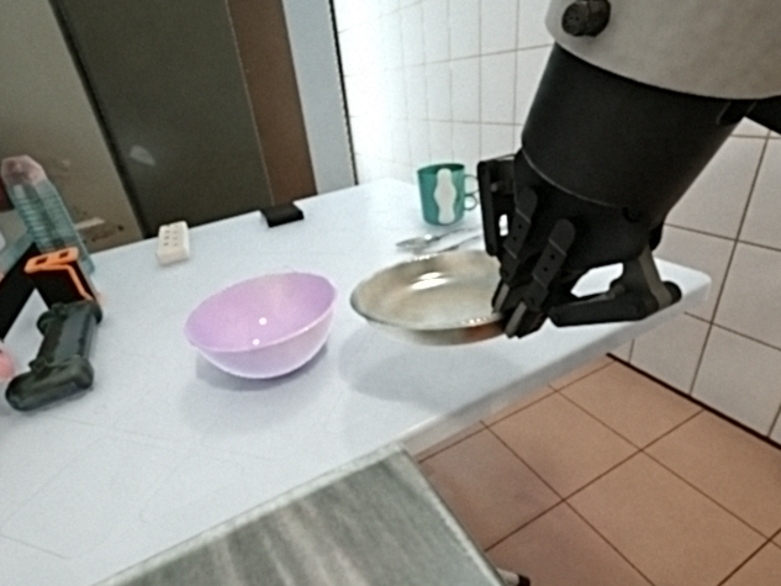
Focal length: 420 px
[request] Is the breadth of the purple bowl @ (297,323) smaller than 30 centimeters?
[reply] yes
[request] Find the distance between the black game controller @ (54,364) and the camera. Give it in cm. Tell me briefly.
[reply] Estimated at 43.8 centimeters.
